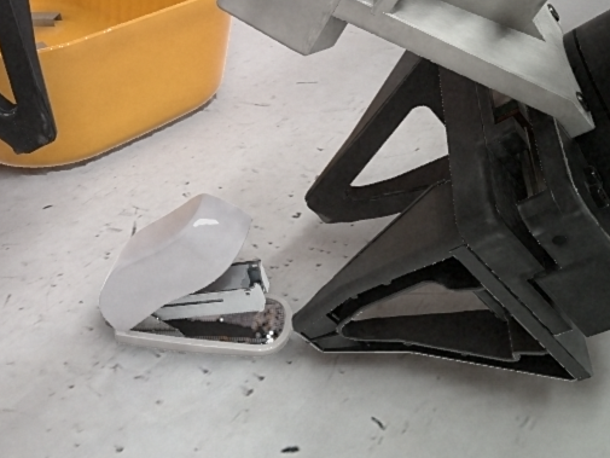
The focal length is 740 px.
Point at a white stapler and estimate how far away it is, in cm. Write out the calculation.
Position in the image: (173, 289)
Edges: (156, 220), (215, 355)
Span in pixels = sqrt((215 - 156)**2 + (355 - 220)**2) = 147 px
Real span ~ 4.9 cm
Depth = focal length * real span / span in pixels = 740 * 4.9 / 147 = 24.7 cm
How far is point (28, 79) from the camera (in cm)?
24.1
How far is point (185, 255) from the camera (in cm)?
22.9
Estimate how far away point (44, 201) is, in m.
0.33
